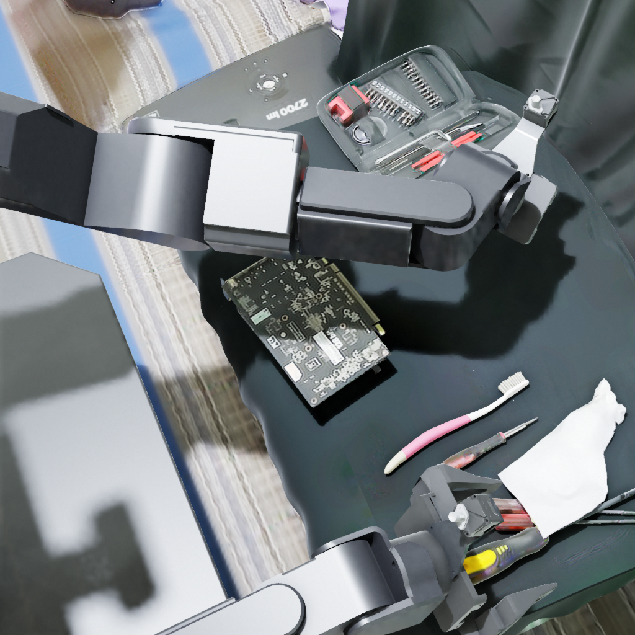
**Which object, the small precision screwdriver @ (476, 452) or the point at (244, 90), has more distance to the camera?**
the point at (244, 90)

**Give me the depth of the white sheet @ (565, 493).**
about 106.6 cm

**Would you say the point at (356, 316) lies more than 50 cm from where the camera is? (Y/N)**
Y

